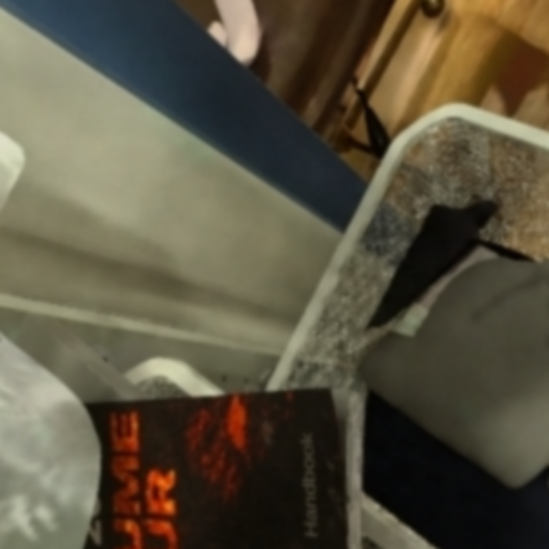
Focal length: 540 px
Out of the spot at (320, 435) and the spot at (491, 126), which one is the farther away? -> The spot at (491, 126)
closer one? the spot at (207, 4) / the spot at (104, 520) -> The spot at (104, 520)
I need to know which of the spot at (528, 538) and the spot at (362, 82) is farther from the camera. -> The spot at (362, 82)
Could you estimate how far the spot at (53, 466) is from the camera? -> Approx. 190 mm
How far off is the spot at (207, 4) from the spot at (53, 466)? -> Approx. 820 mm
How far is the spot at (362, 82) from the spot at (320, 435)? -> Approx. 1196 mm
